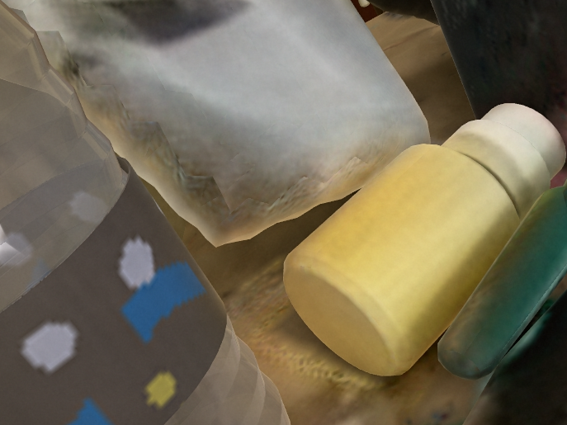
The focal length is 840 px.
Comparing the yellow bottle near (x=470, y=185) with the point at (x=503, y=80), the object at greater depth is the point at (x=503, y=80).
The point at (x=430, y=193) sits 0.179 m from the camera.
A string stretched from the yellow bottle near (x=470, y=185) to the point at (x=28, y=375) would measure 0.098 m.
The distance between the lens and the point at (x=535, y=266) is 0.157 m.
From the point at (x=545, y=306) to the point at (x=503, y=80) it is 0.062 m.
